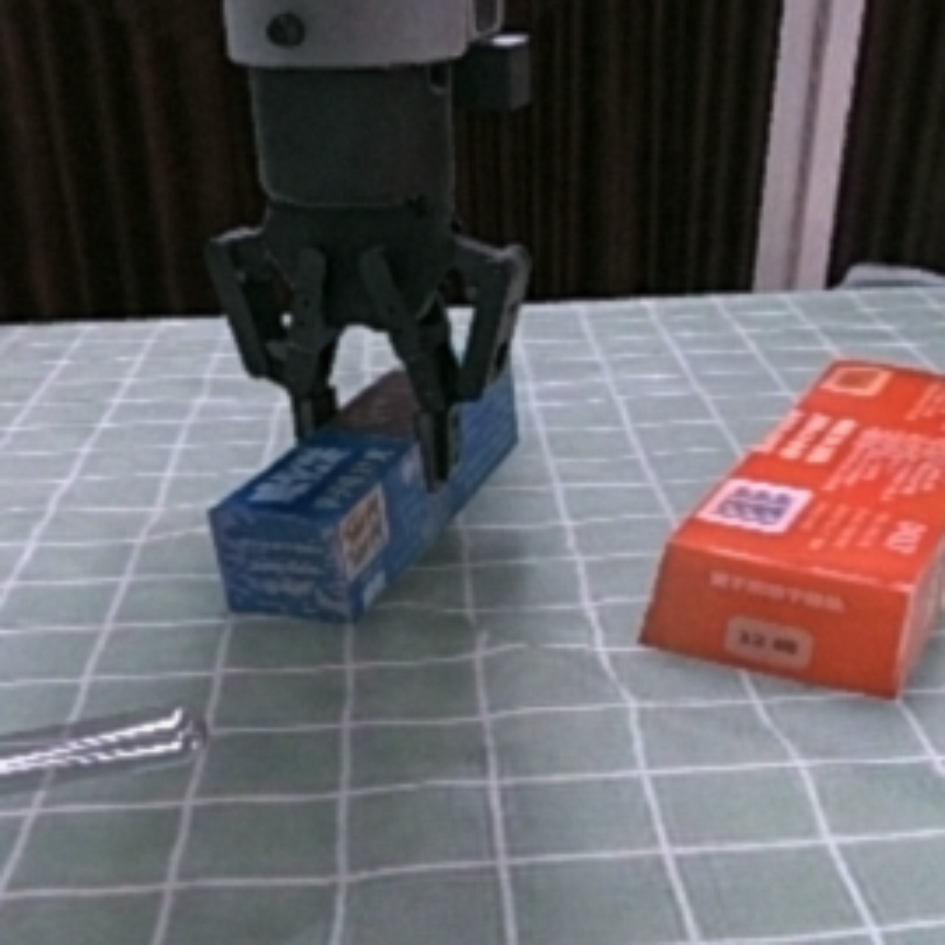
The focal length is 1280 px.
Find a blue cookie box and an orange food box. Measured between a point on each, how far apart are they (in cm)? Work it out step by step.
Blue cookie box: at (341, 558), depth ≈ 47.5 cm
Orange food box: at (768, 572), depth ≈ 43.4 cm
Gap in the image plane ≈ 15.1 cm
Depth gap = 47.5 - 43.4 = 4.1 cm
Straight-line distance = √(gap in the image plane² + depth gap²) = √(15.1² + 4.1²) = 15.6 cm
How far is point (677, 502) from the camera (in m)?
0.58
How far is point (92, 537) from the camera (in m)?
0.56
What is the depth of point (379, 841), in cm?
37.5
